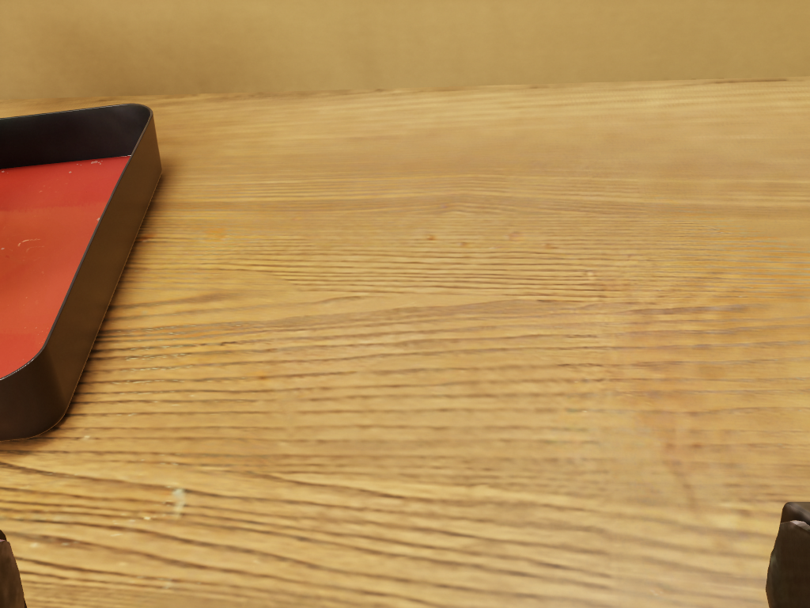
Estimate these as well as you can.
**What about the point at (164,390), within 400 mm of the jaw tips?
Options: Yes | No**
Yes

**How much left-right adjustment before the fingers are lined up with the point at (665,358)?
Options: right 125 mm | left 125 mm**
right 125 mm

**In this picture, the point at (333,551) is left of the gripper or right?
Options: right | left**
left

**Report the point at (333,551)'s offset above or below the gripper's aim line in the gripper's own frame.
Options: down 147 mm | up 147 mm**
down 147 mm

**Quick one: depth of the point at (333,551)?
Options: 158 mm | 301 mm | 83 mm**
301 mm

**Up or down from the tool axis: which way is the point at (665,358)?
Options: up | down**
down

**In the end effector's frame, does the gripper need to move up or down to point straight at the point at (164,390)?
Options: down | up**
down

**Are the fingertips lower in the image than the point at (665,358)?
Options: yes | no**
yes

